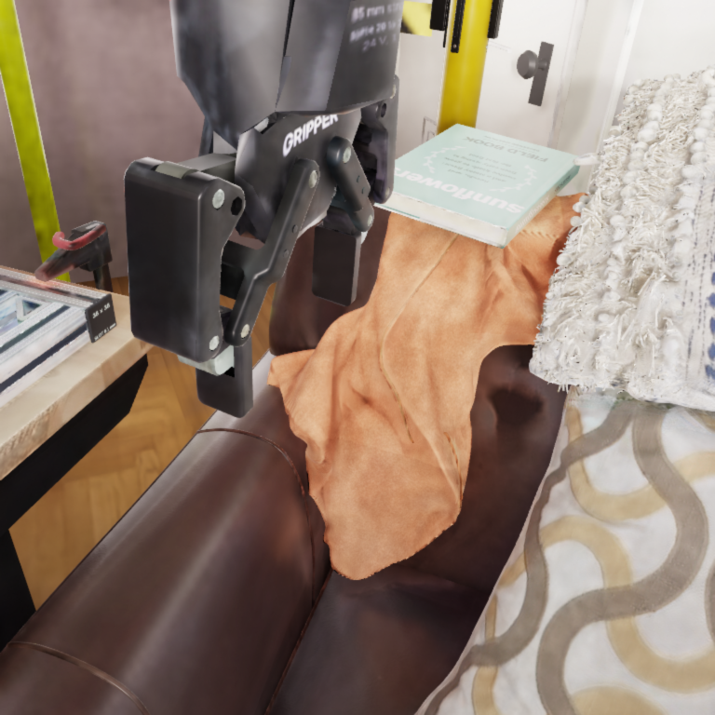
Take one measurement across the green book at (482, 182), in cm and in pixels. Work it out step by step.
True size: about 16.4 cm
Opposite edges: (402, 156), (547, 204)
Size in pixels = sqrt((547 - 402)^2 + (204 - 156)^2) = 153 px
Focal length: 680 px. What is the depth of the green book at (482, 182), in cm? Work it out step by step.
Distance = focal length * true size / size in pixels = 680 * 16.4 / 153 = 72.9 cm
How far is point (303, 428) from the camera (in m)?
0.668
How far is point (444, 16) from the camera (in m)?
1.021
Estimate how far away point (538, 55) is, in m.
1.485
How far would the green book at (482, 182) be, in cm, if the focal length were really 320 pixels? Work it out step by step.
Distance = focal length * true size / size in pixels = 320 * 16.4 / 153 = 34.3 cm
